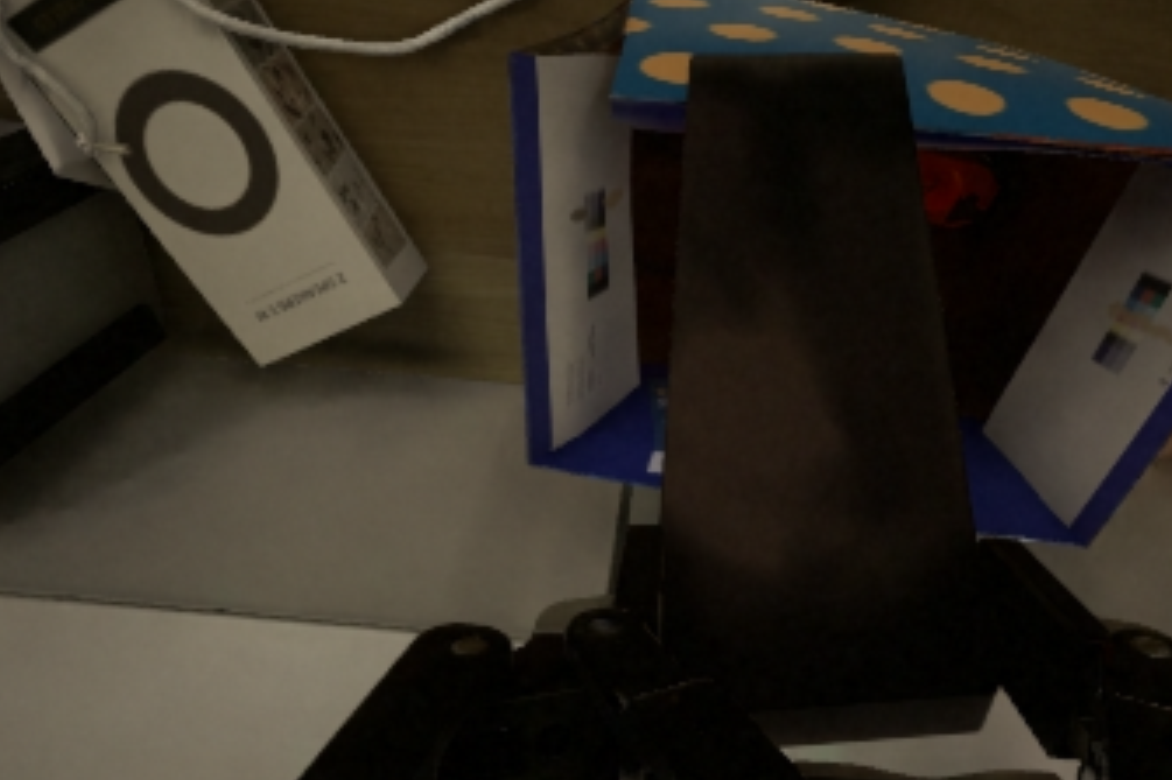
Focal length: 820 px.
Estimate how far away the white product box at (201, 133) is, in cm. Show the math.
Actual span: about 12.4 cm
Edge pixels: (115, 189), (300, 70)
Apparent span = sqrt((300 - 115)^2 + (189 - 70)^2) = 220 px
Depth = focal length * actual span / apparent span = 820 * 12.4 / 220 = 46.2 cm
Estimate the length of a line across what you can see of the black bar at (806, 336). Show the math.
Actual span: about 15.7 cm
Edge pixels: (785, 52), (837, 744)
Apparent span = sqrt((837 - 785)^2 + (744 - 52)^2) = 694 px
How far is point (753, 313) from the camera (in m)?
0.179
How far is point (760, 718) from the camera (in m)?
0.153
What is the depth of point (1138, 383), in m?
0.325
